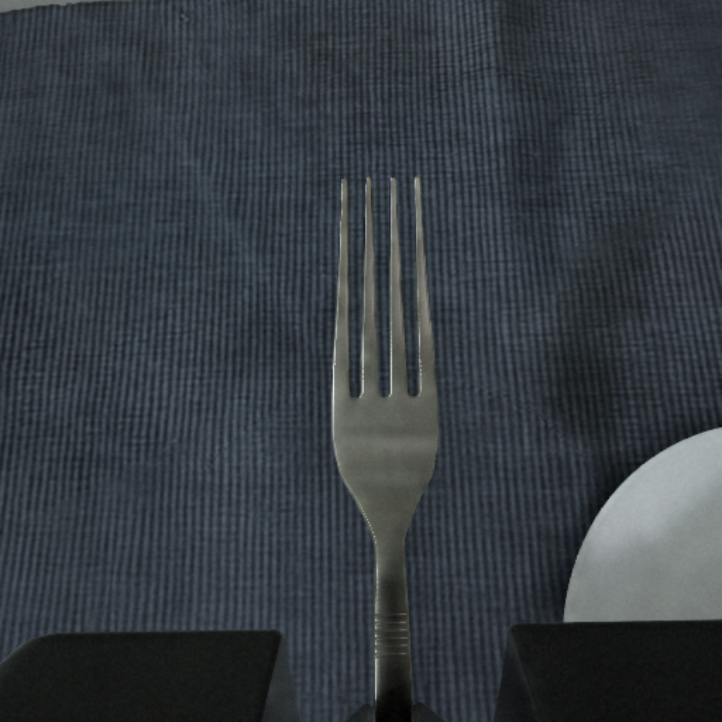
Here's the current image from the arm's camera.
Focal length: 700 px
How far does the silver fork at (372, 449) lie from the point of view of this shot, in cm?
16.3 centimetres from the camera.
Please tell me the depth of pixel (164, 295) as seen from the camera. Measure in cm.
Approximately 25.1 centimetres.
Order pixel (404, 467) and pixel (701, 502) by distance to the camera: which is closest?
Pixel (404, 467) is in front.
